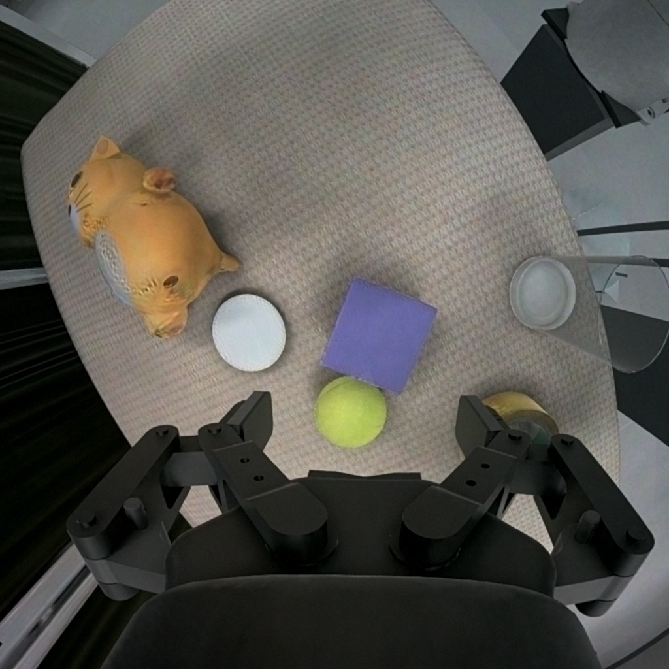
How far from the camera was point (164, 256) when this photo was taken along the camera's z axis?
231 millimetres

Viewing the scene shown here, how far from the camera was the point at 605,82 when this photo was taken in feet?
0.680

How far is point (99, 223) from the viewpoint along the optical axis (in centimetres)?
23.7

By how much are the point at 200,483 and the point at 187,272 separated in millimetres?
188

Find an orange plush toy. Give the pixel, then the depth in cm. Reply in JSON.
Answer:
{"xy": [108, 217], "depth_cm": 22.8}

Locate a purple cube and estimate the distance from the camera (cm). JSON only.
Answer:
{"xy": [387, 326], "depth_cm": 24.5}

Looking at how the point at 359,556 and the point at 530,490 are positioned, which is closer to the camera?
the point at 359,556

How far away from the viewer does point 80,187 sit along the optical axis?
8.83 inches

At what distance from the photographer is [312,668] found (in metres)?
0.016

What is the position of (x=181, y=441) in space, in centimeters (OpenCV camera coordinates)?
(-5.4, 3.8, 10.5)

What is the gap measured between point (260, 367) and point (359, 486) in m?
0.258

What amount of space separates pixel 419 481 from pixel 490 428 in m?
0.042

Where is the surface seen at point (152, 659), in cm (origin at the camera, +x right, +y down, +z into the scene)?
(-1.7, 3.0, 1.7)

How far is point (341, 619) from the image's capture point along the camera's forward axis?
0.069 ft

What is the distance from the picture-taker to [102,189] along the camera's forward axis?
0.750ft

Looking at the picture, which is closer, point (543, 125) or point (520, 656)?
point (520, 656)

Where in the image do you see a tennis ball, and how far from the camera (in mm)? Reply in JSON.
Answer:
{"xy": [354, 415], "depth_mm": 272}

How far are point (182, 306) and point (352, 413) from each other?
0.176 meters

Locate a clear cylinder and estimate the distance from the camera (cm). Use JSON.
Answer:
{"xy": [594, 319], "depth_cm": 15.7}

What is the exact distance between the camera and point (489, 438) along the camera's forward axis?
105 mm

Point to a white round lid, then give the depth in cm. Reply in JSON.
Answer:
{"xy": [239, 332], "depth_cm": 31.9}
